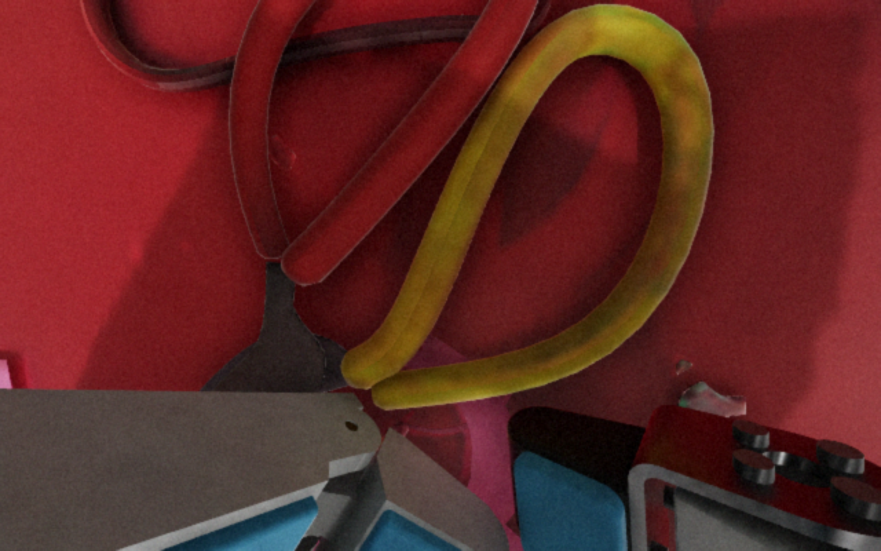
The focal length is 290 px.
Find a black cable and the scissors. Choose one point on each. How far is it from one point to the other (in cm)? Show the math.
Black cable: at (309, 50), depth ≈ 6.7 cm
Scissors: at (496, 126), depth ≈ 5.9 cm
Difference in the image plane ≈ 4.6 cm
Depth difference = 6.7 - 5.9 = 0.8 cm
Straight-line distance = √(difference in the image plane² + depth difference²) = √(4.6² + 0.8²) = 4.7 cm
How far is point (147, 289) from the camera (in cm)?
8.0
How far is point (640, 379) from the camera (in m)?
0.07
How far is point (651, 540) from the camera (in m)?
0.05
